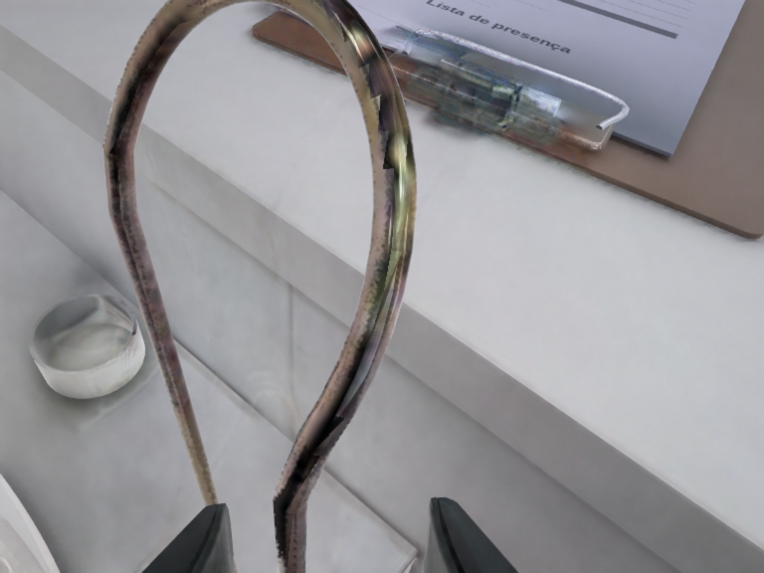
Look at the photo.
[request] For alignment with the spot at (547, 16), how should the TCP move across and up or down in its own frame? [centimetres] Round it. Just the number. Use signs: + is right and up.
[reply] 12, 8
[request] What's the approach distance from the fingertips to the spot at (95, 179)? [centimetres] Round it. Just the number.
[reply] 24
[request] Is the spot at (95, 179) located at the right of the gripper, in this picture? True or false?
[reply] false
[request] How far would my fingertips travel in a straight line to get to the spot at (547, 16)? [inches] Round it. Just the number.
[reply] 12
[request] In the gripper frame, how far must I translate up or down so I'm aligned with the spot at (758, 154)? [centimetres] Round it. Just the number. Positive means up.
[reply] 2
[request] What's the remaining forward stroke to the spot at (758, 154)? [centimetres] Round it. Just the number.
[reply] 18
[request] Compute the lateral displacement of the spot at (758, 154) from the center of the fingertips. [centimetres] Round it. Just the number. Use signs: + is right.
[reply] 19
